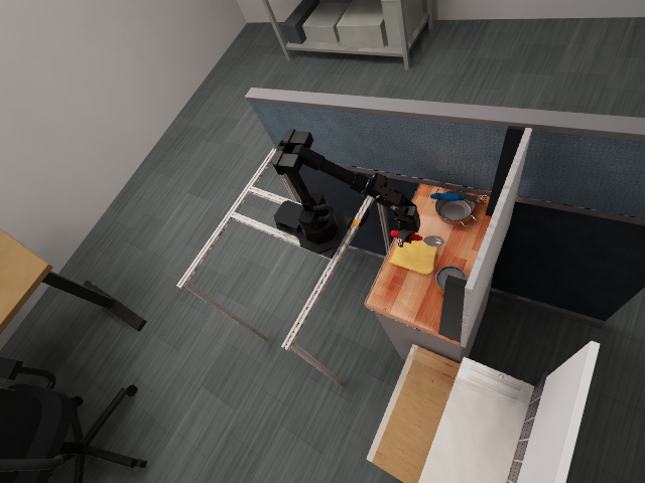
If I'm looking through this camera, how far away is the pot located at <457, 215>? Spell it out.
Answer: One hundred seven centimetres.
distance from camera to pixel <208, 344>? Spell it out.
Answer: One hundred ninety-seven centimetres.
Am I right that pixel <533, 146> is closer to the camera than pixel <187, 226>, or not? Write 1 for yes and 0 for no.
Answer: 1
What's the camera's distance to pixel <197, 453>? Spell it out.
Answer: One hundred seventy-two centimetres.
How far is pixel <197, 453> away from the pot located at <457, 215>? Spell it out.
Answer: One hundred fifty-eight centimetres.
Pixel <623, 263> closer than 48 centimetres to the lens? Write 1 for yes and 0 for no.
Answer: 0
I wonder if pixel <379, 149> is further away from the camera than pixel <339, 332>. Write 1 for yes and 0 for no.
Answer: 0
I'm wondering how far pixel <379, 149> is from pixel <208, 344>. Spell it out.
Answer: One hundred forty-three centimetres.
